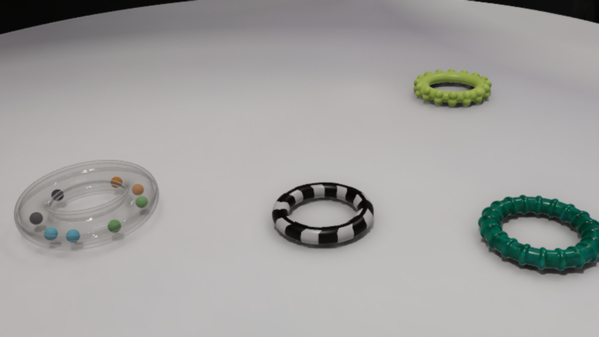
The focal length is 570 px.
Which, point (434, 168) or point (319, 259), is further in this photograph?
point (434, 168)

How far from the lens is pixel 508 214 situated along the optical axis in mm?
336

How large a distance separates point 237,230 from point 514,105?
0.280 m

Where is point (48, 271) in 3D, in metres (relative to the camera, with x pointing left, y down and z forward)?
(0.136, 0.056, 0.309)

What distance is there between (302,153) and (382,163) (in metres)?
0.061

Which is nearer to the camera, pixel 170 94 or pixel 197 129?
pixel 197 129

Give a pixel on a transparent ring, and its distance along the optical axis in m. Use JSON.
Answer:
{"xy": [102, 175], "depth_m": 0.368}

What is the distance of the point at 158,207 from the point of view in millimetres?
363

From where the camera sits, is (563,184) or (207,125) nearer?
(563,184)

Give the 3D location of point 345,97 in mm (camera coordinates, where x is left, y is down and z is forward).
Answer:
(-42, -64, 519)

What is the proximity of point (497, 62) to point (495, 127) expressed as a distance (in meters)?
0.170

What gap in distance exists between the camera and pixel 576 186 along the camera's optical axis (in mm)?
363

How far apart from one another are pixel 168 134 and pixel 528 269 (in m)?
0.294

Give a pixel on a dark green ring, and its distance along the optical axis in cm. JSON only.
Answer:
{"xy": [575, 256], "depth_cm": 28.5}

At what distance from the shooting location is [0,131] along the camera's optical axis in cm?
48.7

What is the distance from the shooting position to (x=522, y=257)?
0.289 metres

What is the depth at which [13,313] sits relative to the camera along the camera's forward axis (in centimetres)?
28.1

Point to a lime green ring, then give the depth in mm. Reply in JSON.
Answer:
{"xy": [479, 83], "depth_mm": 505}

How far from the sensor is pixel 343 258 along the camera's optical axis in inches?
12.11

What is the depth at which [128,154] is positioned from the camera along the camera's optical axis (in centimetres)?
43.5
